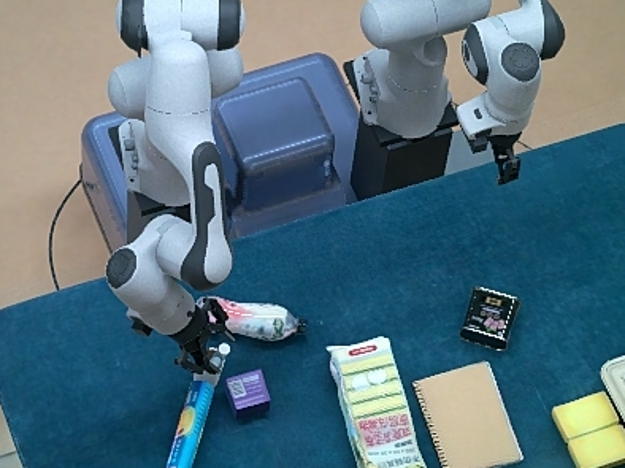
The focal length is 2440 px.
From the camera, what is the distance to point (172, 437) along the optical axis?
14.725 ft

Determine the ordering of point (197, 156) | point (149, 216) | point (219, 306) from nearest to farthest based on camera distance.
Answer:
point (197, 156)
point (219, 306)
point (149, 216)

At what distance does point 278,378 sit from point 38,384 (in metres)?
0.447

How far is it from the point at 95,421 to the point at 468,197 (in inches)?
34.51

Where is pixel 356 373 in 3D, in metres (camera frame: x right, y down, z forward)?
(0.081, 0.258, 4.501)

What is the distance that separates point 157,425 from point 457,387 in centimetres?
56.6

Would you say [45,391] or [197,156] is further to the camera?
[45,391]

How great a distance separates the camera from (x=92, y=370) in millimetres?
4548

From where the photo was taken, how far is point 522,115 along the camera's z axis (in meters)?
4.281

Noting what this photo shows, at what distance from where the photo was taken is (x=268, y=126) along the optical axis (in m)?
4.831

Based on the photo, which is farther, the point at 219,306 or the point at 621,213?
the point at 621,213

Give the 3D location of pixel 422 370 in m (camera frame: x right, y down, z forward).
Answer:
(0.208, 0.257, 4.595)

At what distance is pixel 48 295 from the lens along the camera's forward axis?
462.4cm

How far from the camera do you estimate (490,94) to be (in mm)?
4258

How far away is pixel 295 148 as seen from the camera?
4814 mm

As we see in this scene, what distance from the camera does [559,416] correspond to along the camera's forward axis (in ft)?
14.853

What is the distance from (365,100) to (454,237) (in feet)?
1.132
